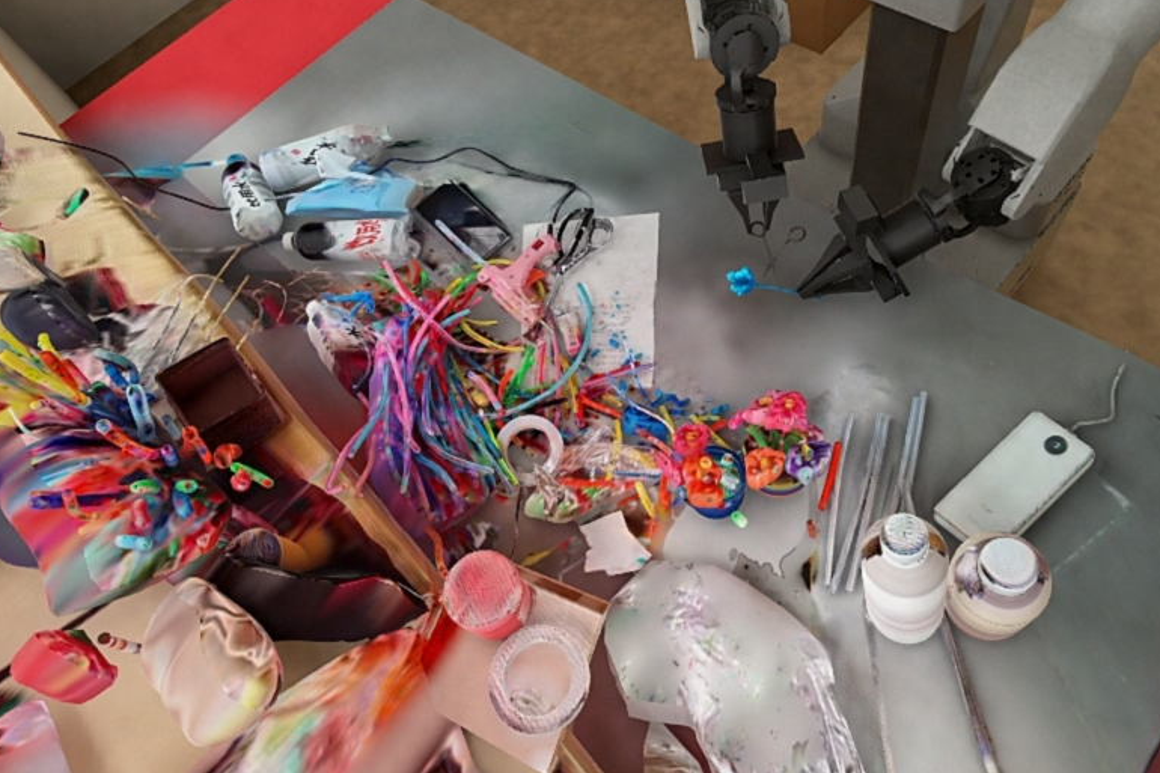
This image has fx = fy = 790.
The distance separating the pink hot glue gun at (518, 293) and the blue pot at (704, 482) is roughly 38.2 centimetres.
The width of the blue pot at (704, 482) is 6.9 centimetres.
